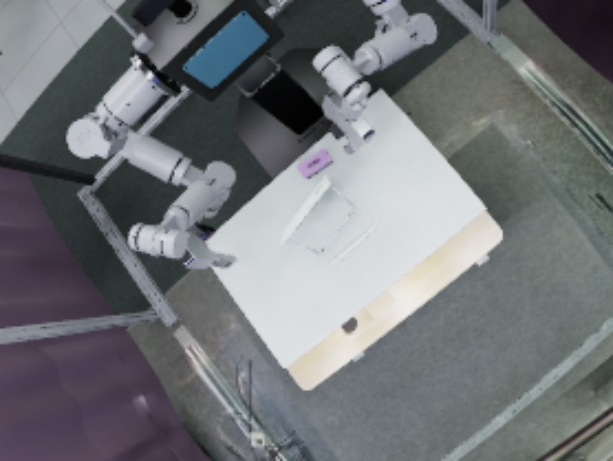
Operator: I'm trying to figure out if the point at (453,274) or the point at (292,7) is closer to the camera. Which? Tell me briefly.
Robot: The point at (453,274), I think.
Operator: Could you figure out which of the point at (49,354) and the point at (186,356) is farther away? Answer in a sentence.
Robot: The point at (186,356) sits farther back.
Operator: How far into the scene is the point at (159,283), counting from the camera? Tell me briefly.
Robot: 2.57 m.
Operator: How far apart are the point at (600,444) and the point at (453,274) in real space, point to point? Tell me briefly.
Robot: Approximately 1.15 m.
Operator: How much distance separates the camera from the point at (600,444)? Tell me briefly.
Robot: About 1.92 m from the camera.
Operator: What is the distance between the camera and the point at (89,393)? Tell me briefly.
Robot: 2.02 m.
